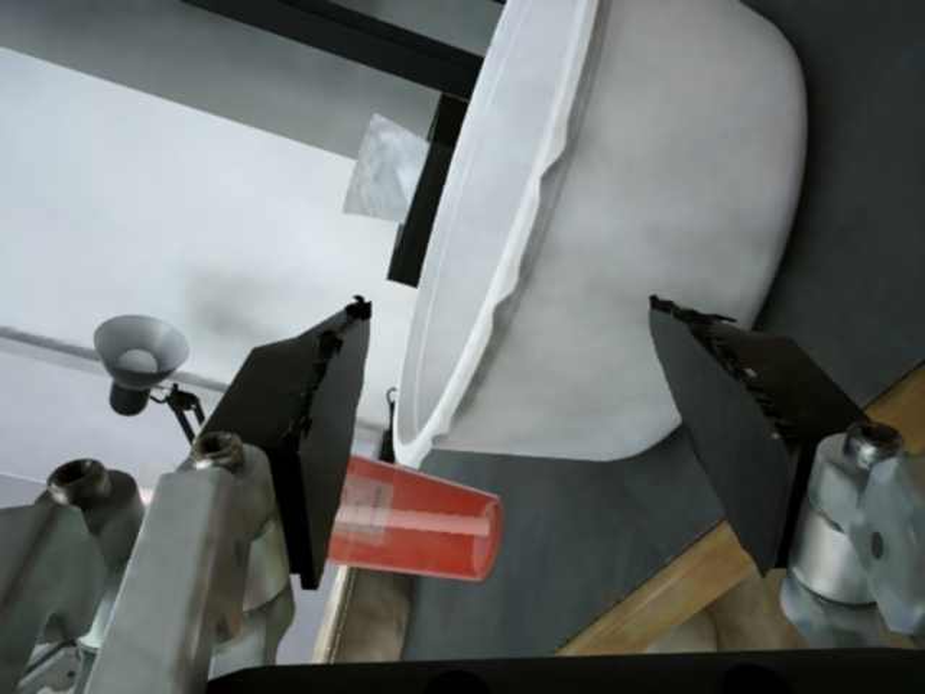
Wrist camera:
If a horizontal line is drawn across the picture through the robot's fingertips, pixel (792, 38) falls above it.
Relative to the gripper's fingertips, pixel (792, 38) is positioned 11.2 cm right, 4.3 cm up and 15.0 cm forward.
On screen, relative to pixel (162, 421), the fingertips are higher.
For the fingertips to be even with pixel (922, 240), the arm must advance 3.5 cm.
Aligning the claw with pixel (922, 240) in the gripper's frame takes 10.3 cm right and 0.3 cm up.
